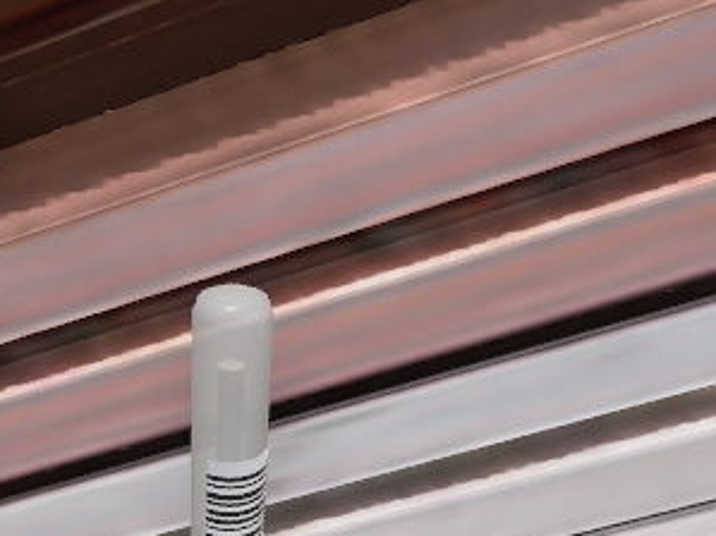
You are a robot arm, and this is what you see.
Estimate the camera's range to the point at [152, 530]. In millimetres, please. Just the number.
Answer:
125
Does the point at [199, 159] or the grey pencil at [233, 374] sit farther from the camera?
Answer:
point at [199, 159]
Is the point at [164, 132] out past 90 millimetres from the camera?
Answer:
Yep.
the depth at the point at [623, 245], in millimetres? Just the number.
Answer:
124
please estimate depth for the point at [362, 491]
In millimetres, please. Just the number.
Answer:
139
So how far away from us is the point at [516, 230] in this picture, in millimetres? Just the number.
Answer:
123
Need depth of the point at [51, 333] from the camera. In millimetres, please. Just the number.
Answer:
124
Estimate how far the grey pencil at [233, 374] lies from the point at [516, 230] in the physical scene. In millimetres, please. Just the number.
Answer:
53
